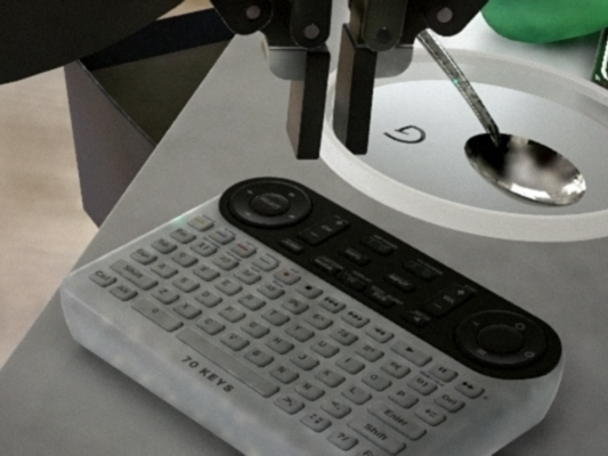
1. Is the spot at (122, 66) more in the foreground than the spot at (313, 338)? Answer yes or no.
No
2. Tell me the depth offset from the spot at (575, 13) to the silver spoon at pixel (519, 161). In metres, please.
-0.197
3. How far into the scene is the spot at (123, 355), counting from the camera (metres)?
0.495
